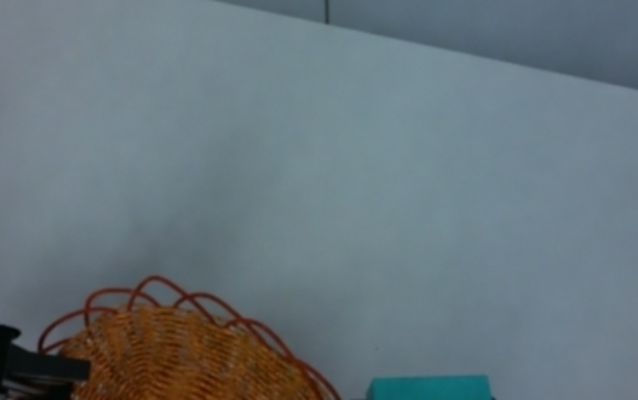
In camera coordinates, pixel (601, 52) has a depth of 43.9 centimetres.
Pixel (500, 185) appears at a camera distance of 40.0 centimetres.
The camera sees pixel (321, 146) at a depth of 42.3 centimetres.
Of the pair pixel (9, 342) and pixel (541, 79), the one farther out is pixel (541, 79).
